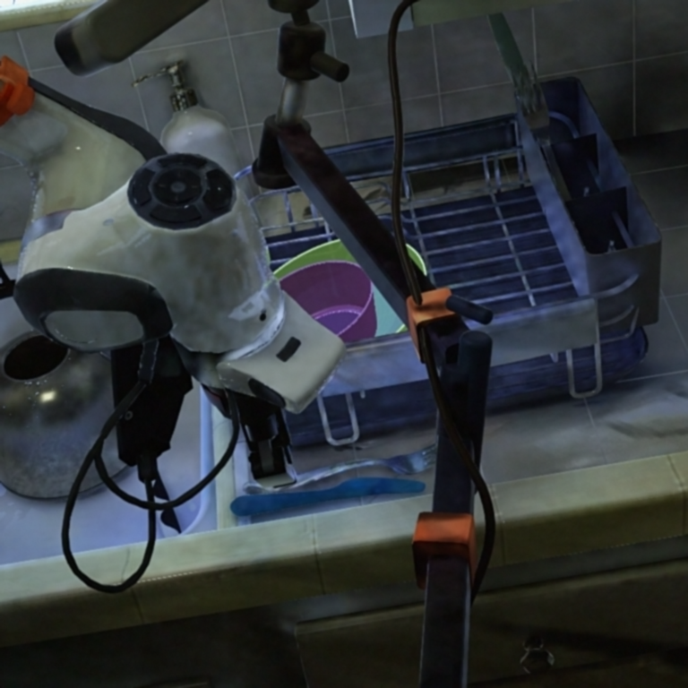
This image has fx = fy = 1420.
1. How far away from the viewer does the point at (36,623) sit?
1.21 m
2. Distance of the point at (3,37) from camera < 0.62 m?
Nope
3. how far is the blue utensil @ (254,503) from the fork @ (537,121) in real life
0.46 m
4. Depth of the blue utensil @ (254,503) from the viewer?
1.25 m
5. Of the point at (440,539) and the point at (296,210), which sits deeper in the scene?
The point at (296,210)
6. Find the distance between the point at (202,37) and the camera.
1.50 m
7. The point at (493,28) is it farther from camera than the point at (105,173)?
Yep
